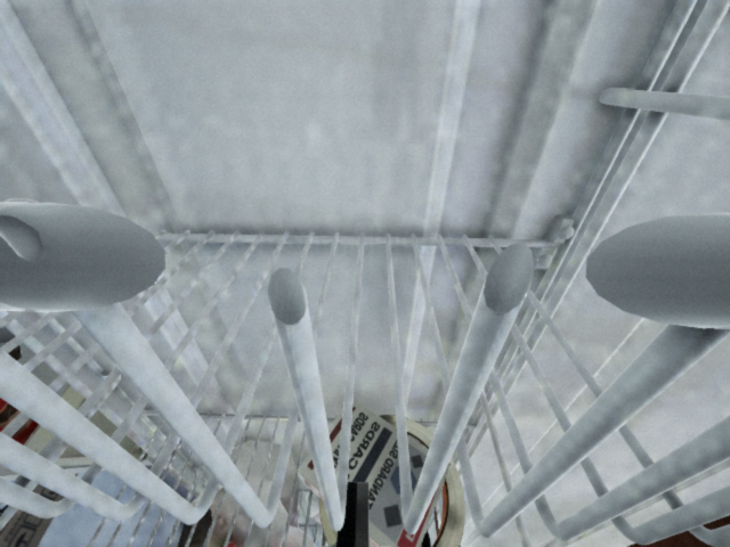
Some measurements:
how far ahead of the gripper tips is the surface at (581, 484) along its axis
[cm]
23.3 centimetres.
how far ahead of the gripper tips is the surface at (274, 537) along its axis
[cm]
12.5 centimetres.
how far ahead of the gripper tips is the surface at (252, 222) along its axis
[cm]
2.6 centimetres.
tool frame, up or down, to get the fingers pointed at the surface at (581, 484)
Down.
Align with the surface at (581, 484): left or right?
Right.
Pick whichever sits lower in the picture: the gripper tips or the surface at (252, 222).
The gripper tips.
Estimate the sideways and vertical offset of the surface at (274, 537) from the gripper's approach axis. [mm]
Left 78 millimetres / down 136 millimetres.
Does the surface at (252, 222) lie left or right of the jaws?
Left.
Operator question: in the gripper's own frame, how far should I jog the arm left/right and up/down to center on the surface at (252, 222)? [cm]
Left 5.6 centimetres / up 12.9 centimetres.
